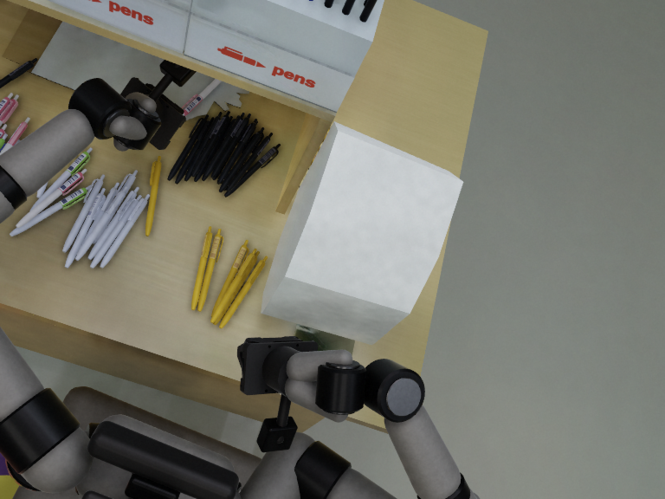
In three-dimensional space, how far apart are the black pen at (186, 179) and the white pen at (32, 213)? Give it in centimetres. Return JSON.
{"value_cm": 24.6}
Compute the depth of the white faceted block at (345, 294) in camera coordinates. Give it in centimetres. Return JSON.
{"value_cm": 97.3}
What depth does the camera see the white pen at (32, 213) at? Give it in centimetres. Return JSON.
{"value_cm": 116.3}
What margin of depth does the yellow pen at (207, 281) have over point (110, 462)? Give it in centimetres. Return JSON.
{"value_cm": 33.5}
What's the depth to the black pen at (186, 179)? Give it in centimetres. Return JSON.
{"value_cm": 126.6}
